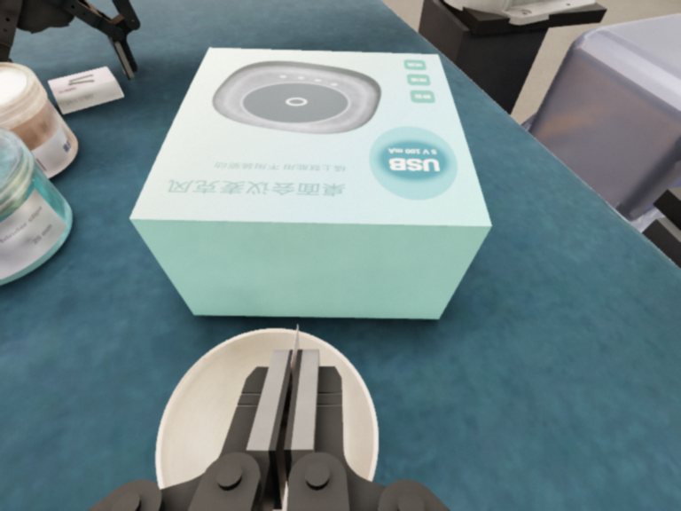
**Question:** What's the depth of the spot at pixel <421, 142> in this frame (meters)? Roughly is fine. Use a full sentence.
**Answer:** The camera sees the spot at pixel <421, 142> at a depth of 0.20 meters.

**Question:** So how far away from us is the small white box at <107, 88> in this picture (meters)? Roughly is fine. Use a full sentence.
**Answer:** The small white box at <107, 88> lies at roughly 0.38 meters from the camera.

**Question:** Determine the distance from the small white box at <107, 88> to the teal box at <323, 222>. Measure in meters. Roughly is fine. Use a full sentence.
**Answer:** The small white box at <107, 88> and the teal box at <323, 222> are 0.35 meters apart.

**Question:** how far apart the spot at pixel <23, 268> and the spot at pixel <445, 188>
Measure in meters. Roughly is fine. Use a full sentence.
**Answer:** A straight line from the spot at pixel <23, 268> to the spot at pixel <445, 188> would be 0.28 meters long.

**Question:** how far the spot at pixel <400, 145> from the spot at pixel <274, 260>
Measure in meters. Roughly is fine. Use a full sentence.
**Answer:** The spot at pixel <400, 145> and the spot at pixel <274, 260> are 0.09 meters apart.

**Question:** distance camera the spot at pixel <56, 82>
Measure in meters. Roughly is fine. Use a full sentence.
**Answer:** The range from the camera to the spot at pixel <56, 82> is 0.37 meters.

